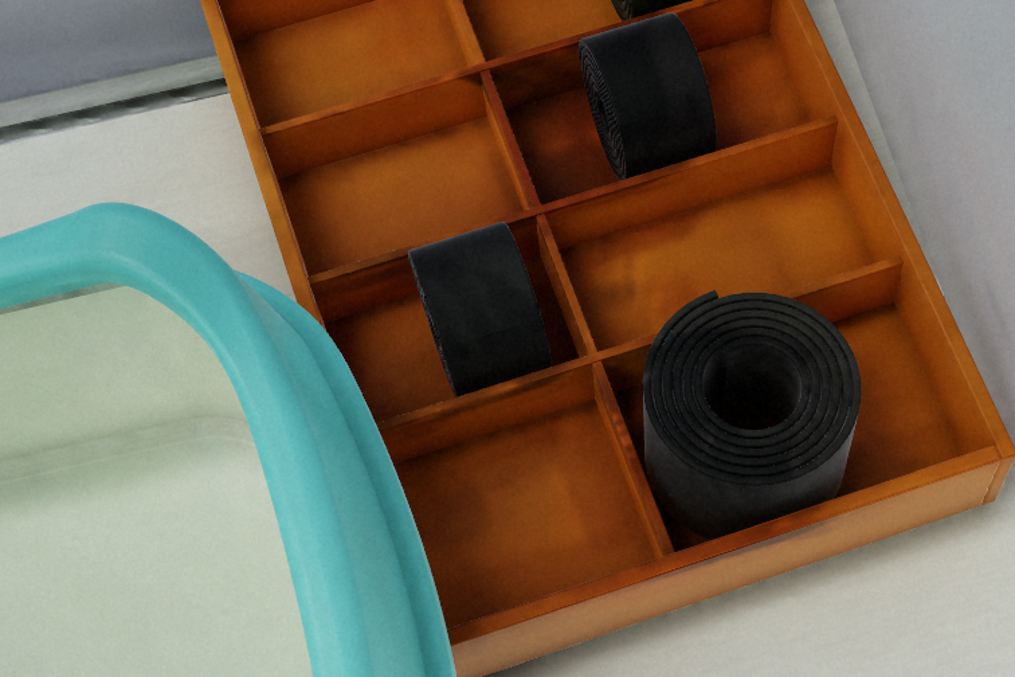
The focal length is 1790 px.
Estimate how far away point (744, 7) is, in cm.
81.9
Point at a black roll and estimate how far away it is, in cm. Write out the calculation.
Location: (496, 328)
Edges: (429, 324), (534, 291)
Size in pixels = √((534 - 429)² + (324 - 291)²) = 110 px
Actual size ≈ 4.7 cm
Depth = focal length × actual size / size in pixels = 1790 × 4.7 / 110 = 76.5 cm
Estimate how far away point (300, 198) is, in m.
0.81
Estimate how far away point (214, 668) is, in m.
0.73
